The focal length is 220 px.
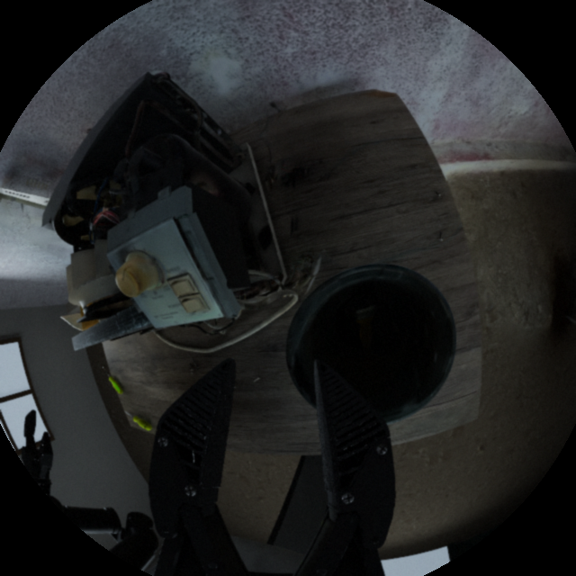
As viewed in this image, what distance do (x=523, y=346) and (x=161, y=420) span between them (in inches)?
69.17

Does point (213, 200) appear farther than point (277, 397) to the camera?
No

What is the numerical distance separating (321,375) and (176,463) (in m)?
0.08

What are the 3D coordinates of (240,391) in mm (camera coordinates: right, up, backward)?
(-104, -227, -440)

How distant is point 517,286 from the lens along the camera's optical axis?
0.81m

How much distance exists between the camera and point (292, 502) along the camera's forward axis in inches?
15.54

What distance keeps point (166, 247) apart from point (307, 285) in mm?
285

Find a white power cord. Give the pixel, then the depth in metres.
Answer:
[291,303], 0.381 metres

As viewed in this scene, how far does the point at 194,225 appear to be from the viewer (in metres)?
0.13

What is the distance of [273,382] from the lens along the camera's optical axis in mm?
418

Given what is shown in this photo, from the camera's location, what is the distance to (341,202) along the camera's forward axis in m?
0.37

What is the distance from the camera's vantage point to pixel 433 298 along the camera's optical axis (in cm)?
17.4

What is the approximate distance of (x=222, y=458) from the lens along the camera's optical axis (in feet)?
0.27

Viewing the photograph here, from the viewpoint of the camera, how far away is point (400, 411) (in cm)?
18.6

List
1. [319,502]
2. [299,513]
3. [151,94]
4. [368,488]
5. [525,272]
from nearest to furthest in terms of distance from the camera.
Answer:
[368,488]
[151,94]
[299,513]
[319,502]
[525,272]

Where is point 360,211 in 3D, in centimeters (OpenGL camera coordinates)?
(12.9, 13.6, -36.1)

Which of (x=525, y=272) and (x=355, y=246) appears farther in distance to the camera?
(x=525, y=272)

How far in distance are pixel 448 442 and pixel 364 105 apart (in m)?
1.80
